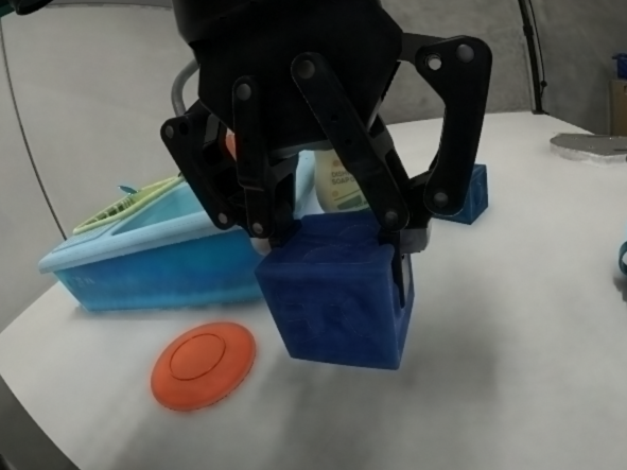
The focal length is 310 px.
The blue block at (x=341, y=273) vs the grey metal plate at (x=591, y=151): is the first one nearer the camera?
yep
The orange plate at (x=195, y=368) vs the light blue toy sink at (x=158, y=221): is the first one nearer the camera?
yep
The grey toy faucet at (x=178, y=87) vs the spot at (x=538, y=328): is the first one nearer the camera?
nope
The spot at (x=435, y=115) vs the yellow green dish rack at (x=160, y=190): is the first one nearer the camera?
nope
